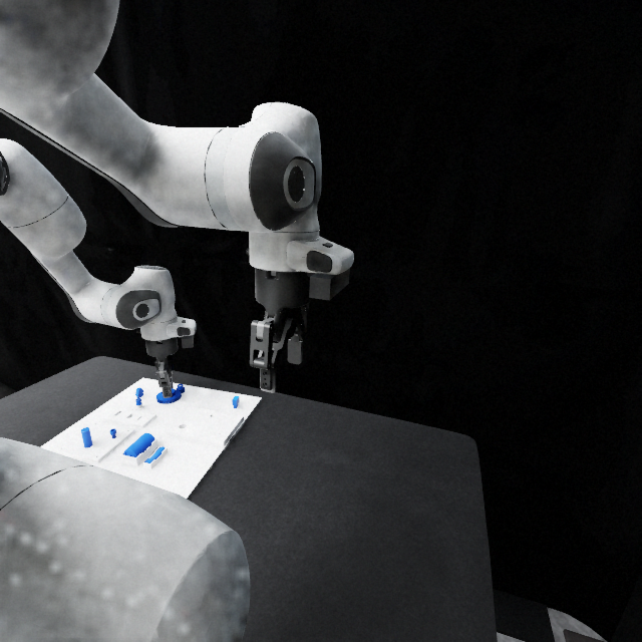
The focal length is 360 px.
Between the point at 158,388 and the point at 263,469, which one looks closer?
the point at 263,469

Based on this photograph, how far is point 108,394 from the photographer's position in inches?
39.83

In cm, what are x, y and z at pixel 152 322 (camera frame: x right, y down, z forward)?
(-40.4, 0.4, 87.4)

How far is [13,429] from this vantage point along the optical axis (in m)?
0.855

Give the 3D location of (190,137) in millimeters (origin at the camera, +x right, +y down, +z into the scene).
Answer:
(-120, -168, 332)

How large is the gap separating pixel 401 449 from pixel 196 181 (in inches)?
28.69

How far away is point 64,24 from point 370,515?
2.395 ft

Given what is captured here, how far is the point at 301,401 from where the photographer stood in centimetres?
101.4

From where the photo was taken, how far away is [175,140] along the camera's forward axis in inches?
13.18

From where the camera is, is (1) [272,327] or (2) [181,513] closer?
(2) [181,513]

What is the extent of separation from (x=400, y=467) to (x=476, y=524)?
0.576 feet

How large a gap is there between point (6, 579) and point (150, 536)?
6.2 cm

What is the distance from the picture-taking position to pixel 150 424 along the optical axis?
0.882 m

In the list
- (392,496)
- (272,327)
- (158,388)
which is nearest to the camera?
(272,327)

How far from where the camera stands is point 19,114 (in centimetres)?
21.6

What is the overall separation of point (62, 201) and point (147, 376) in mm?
632

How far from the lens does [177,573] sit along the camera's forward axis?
16.9 cm

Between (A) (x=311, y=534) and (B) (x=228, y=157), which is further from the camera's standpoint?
(A) (x=311, y=534)

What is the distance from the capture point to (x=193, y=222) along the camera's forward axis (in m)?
0.366

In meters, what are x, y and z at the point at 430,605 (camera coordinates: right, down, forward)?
(0.158, 0.409, 0.522)

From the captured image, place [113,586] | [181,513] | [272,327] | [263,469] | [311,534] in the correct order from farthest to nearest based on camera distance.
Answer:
[263,469], [311,534], [272,327], [181,513], [113,586]

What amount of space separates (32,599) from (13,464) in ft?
0.266

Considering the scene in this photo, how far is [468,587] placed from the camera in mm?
549
